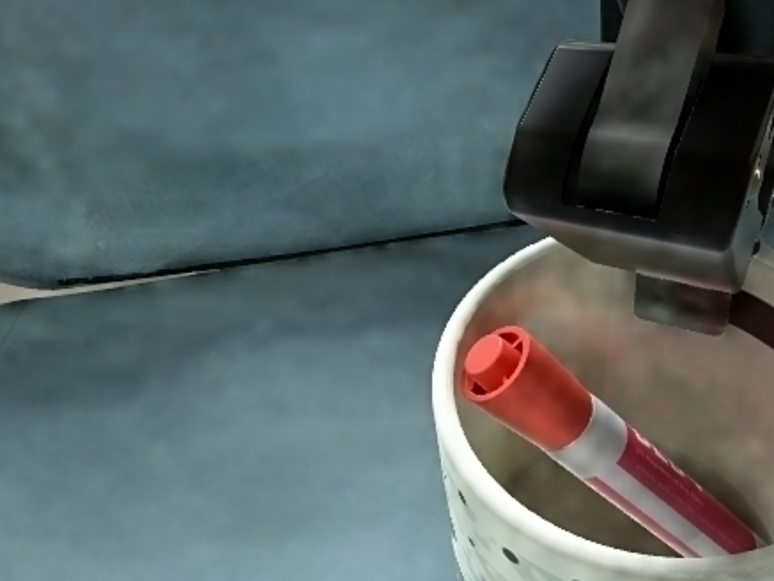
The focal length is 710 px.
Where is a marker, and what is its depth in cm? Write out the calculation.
Pixel: (686, 509)
Edges: (637, 521), (678, 467)
Size in pixels = √((678 − 637)² + (521 − 467)²) = 68 px
Real size ≈ 1.7 cm
Depth = focal length × real size ÷ size in pixels = 710 × 1.7 ÷ 68 = 17.8 cm
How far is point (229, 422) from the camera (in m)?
0.29
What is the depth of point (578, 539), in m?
0.12
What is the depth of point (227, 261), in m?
0.37
